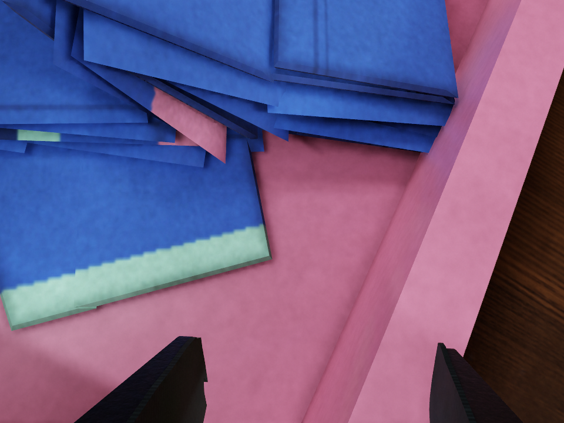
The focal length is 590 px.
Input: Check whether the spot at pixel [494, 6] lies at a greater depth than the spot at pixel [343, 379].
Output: Yes
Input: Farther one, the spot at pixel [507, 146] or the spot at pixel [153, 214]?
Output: Looks like the spot at pixel [153, 214].
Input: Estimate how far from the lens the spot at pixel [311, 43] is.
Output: It's 21.5 cm away.
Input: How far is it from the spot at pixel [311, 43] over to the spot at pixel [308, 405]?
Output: My estimate is 13.2 cm.
